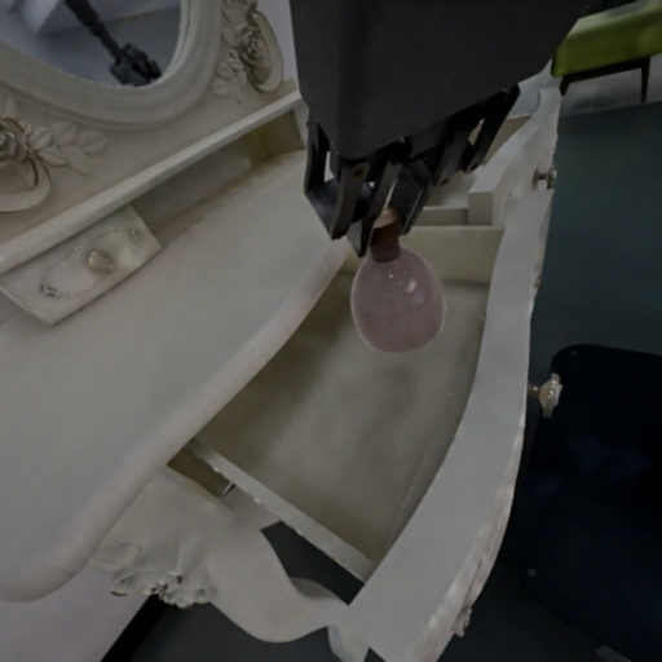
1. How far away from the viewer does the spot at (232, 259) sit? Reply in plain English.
Somewhere near 37.4 cm.
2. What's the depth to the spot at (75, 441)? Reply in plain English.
Around 22.5 cm.
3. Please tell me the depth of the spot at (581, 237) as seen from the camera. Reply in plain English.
Its depth is about 132.7 cm.
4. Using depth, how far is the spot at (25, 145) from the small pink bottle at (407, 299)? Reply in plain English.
I get 54.0 cm.
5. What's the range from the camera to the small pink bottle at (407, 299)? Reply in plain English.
About 23.0 cm.
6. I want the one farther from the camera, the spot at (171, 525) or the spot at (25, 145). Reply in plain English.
the spot at (25, 145)
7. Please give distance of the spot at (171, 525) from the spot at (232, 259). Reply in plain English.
That's roughly 27.0 cm.
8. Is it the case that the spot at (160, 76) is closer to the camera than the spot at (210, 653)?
Yes
